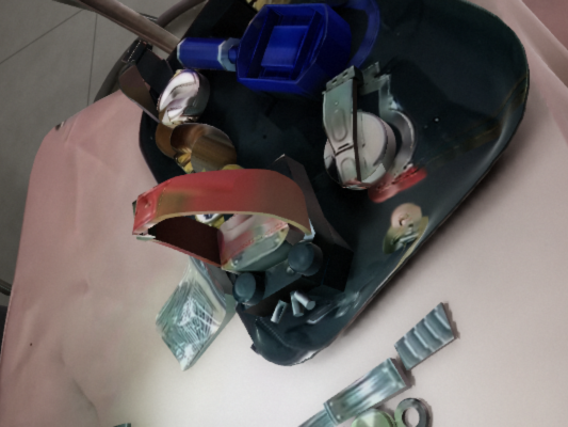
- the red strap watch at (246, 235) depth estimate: 29.1 centimetres
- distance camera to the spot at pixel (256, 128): 37.5 centimetres
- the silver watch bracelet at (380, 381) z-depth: 27.7 centimetres
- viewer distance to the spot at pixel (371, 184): 30.9 centimetres
